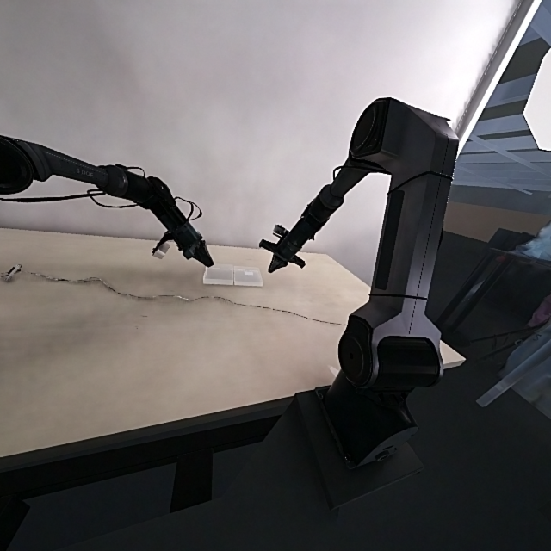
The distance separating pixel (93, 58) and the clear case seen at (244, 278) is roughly 73.5 centimetres.
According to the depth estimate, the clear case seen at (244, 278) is 62.0 centimetres from the camera.
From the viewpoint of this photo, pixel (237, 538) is 17.1 centimetres away.
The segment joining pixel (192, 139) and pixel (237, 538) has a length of 90.0 centimetres.
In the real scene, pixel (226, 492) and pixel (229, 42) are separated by 101.0 centimetres, point to point.
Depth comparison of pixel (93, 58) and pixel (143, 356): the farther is pixel (93, 58).
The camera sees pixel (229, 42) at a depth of 55.4 centimetres.
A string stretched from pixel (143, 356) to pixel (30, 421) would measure 12.3 centimetres.
